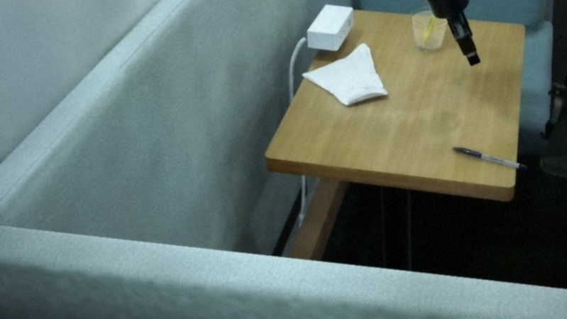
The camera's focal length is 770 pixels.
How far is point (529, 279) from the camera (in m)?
2.195
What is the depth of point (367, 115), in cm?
158.8
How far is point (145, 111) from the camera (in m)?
1.194
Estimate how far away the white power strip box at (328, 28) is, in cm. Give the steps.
Actual size ≈ 12.8 cm
Edge pixels: (315, 51), (343, 6)
Size in the image = √((343 - 315)² + (51 - 6)²) = 53 px
Depth = focal length × actual size / size in the image = 770 × 12.8 / 53 = 186.0 cm
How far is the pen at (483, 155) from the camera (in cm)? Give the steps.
Actual size ≈ 14.4 cm
Edge pixels: (453, 147), (526, 168)
Size in the image = √((526 - 453)² + (168 - 147)²) = 76 px
Depth = focal length × actual size / size in the image = 770 × 14.4 / 76 = 145.9 cm
